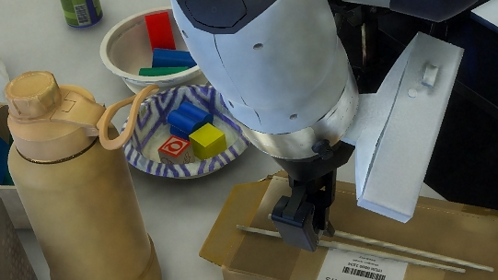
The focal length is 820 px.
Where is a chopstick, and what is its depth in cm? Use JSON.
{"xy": [407, 260], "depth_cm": 75.1}
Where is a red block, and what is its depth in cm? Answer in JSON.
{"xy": [154, 21], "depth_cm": 103.8}
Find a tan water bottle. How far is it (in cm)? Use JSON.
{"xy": [98, 194], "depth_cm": 66.3}
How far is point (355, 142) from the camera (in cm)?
56.8
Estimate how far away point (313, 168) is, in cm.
60.1
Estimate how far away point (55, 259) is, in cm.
70.1
